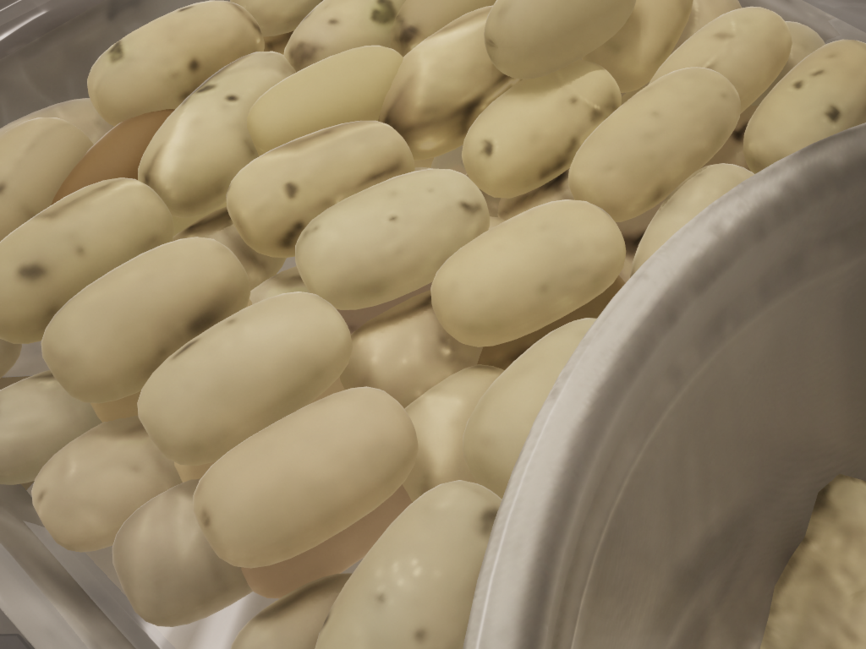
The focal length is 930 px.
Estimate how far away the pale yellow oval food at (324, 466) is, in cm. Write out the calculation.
Actual size ≈ 5.2 cm
Edge pixels: (205, 537), (409, 417)
Size in the image = sqrt((409 - 205)^2 + (537 - 417)^2) = 237 px
Depth = focal length * actual size / size in the image = 930 * 5.2 / 237 = 20.4 cm
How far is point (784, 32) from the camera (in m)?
0.295
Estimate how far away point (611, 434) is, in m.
0.141
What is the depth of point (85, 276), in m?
0.236
